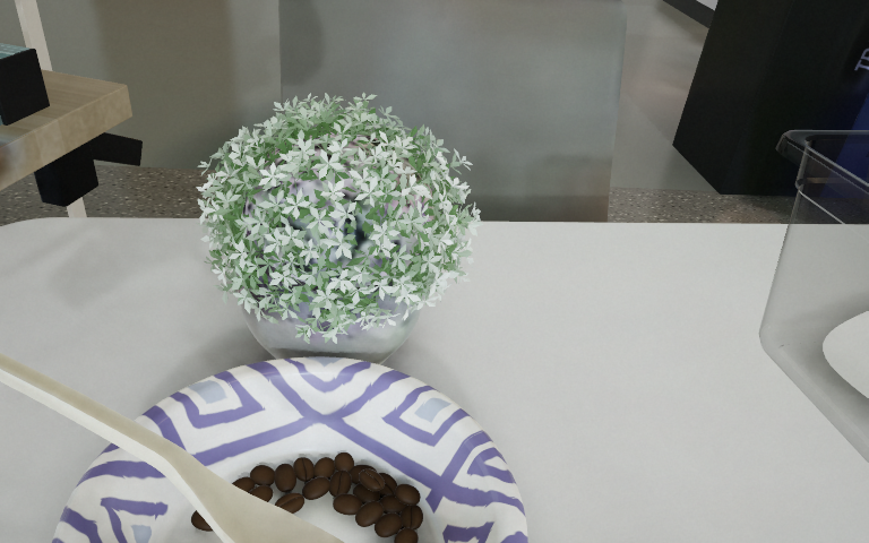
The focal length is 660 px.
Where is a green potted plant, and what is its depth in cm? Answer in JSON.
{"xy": [351, 218], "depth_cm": 24.9}
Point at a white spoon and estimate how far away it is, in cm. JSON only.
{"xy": [221, 496], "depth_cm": 17.2}
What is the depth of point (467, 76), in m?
0.846
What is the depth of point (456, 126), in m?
0.867
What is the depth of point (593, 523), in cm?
26.4
